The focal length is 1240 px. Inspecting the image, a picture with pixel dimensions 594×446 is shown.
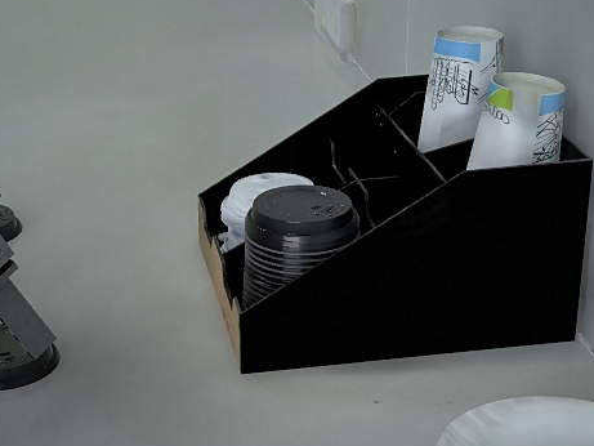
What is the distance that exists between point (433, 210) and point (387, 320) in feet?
0.32

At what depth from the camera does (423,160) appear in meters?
1.02

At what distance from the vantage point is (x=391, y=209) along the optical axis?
1.07 metres

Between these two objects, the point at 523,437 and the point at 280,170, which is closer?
the point at 523,437

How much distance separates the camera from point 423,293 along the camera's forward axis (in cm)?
97.0

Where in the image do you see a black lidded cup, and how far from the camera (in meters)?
(312, 226), 0.944 meters

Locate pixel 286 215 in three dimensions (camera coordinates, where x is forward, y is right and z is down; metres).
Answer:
(0.953, -0.008, -0.005)

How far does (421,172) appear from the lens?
102.8 cm

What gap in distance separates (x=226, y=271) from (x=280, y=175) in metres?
0.14

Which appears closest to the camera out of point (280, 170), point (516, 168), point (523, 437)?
point (523, 437)

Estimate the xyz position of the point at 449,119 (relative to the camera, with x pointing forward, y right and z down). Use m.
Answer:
(1.062, 0.129, -0.088)

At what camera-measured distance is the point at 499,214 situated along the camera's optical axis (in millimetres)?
956

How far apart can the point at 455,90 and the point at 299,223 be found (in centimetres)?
20.5

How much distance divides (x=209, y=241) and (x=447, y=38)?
0.28 metres

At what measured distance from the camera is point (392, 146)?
3.646ft

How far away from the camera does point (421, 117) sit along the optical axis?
44.77 inches

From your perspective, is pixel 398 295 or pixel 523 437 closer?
pixel 523 437

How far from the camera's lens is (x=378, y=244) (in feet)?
3.10
